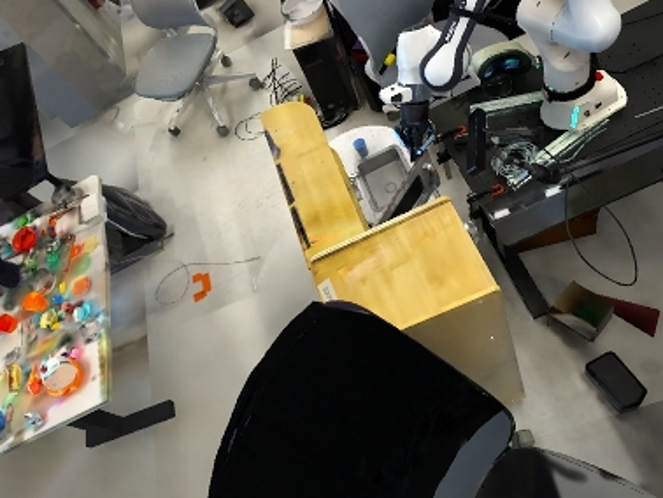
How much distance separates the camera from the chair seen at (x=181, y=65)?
I'd say 3.04m.
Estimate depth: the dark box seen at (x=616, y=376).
Close to 1.92m.
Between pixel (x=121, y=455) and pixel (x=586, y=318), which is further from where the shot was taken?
I think pixel (x=121, y=455).
